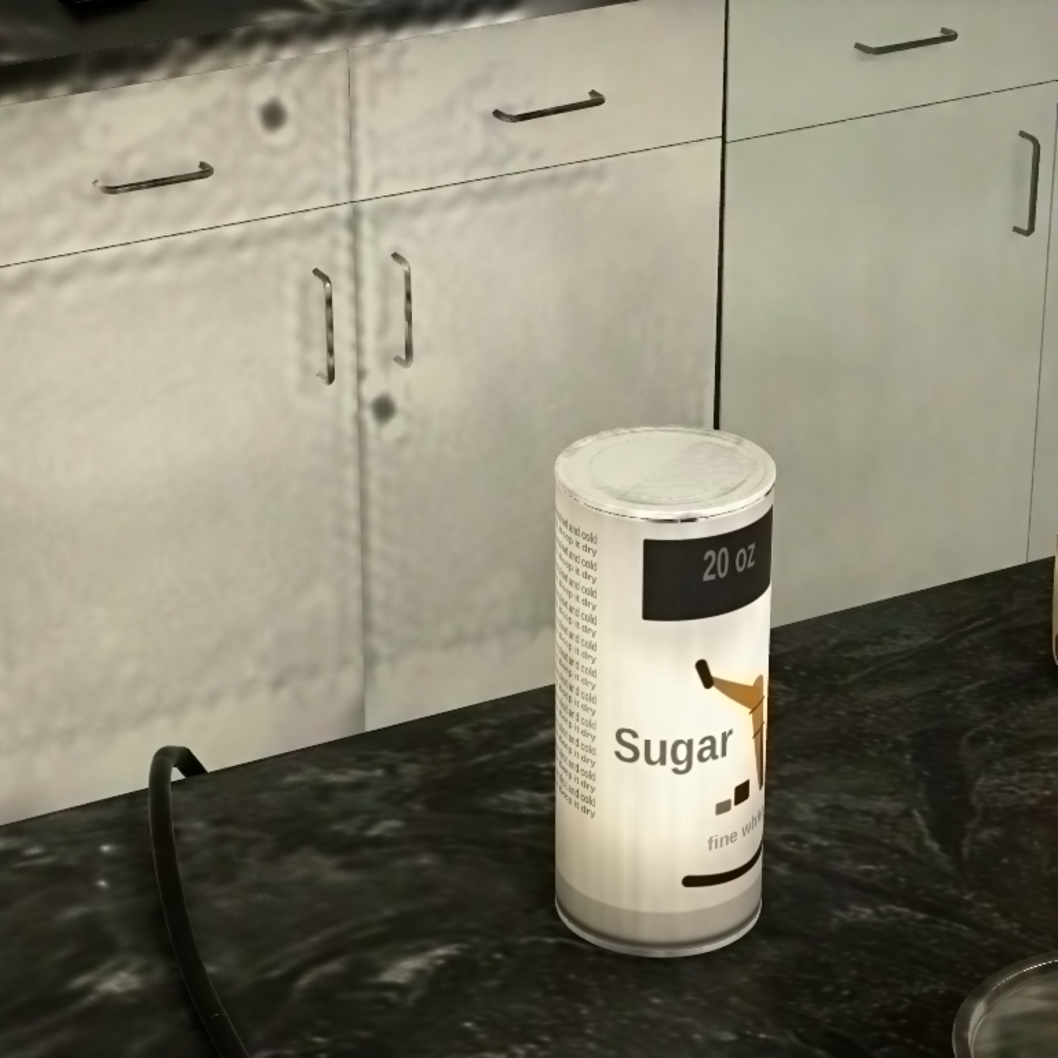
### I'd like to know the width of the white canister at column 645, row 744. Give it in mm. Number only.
76

